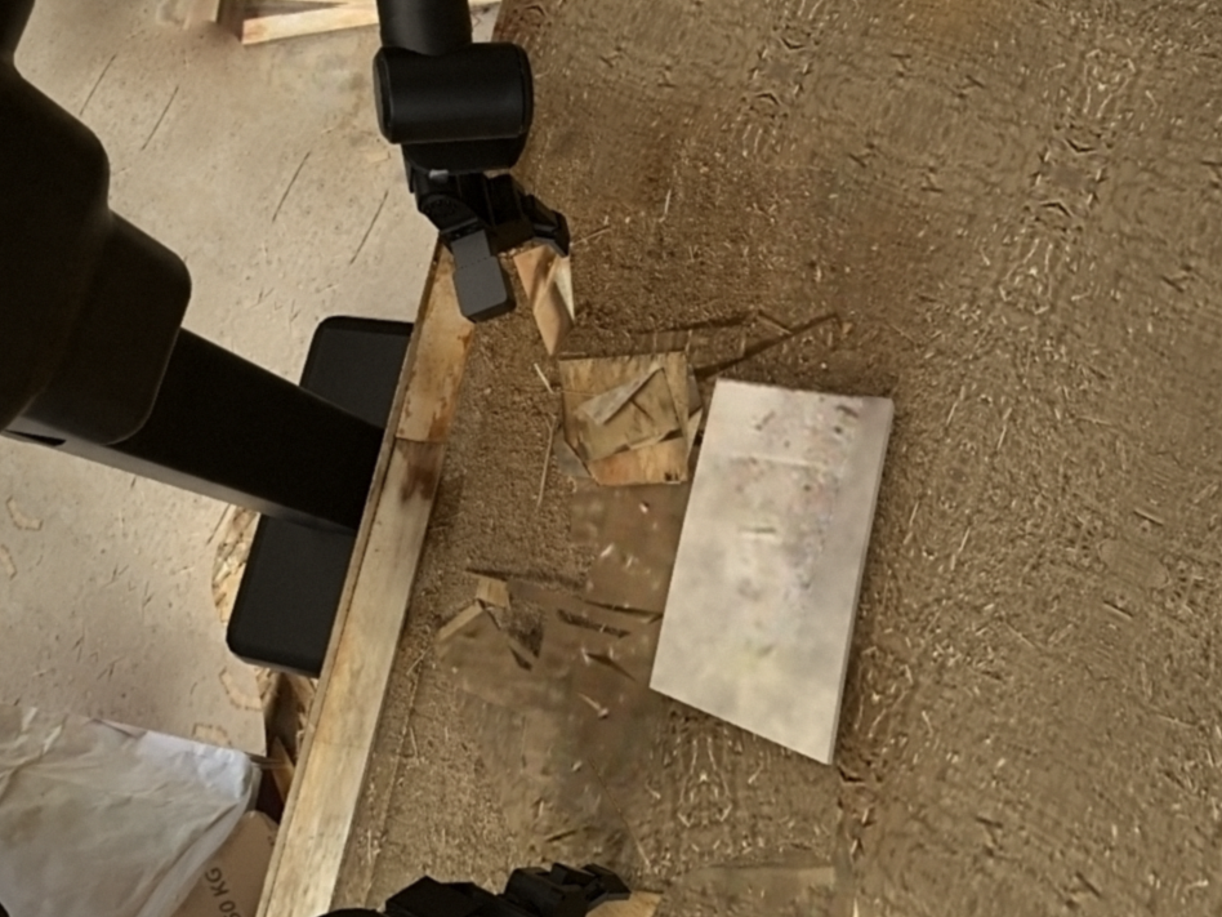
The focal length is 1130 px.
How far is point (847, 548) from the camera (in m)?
1.032
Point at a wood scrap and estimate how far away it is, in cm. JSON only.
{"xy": [557, 316], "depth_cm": 122.8}
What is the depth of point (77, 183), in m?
0.824
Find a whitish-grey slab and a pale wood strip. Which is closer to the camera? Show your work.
Whitish-grey slab: at (771, 673), depth: about 101.4 cm
Pale wood strip: at (375, 648), depth: about 115.8 cm
Depths: 101.4 < 115.8
Answer: whitish-grey slab
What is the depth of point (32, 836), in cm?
148.9
